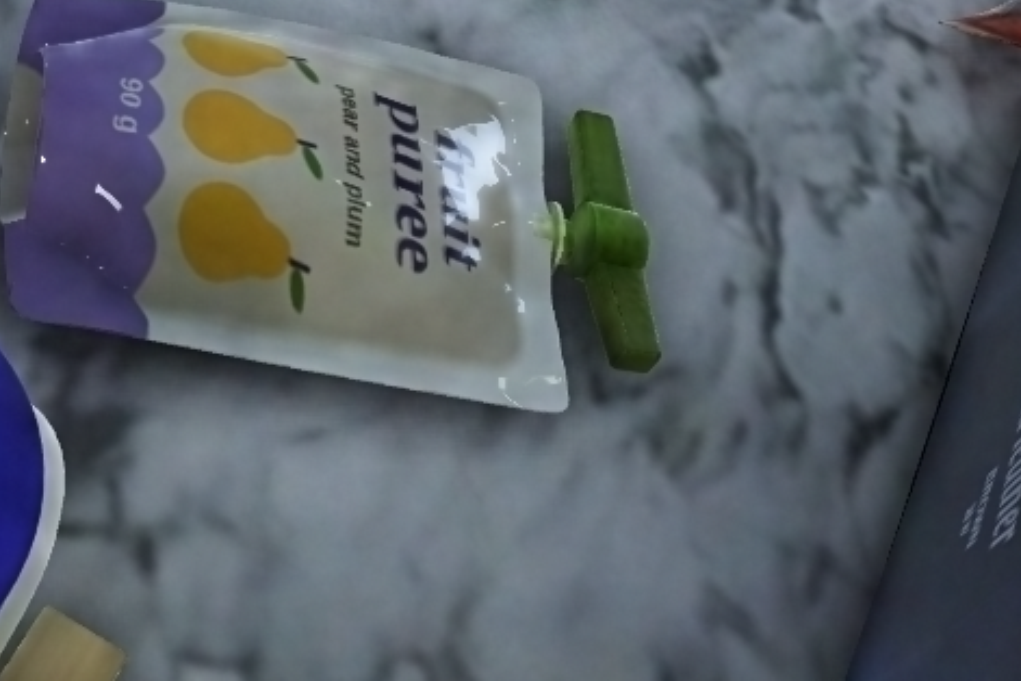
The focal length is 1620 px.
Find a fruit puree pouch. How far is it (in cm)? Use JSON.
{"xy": [189, 126], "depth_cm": 29.2}
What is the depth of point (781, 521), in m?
0.331
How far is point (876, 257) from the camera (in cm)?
38.3
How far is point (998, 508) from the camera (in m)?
0.292
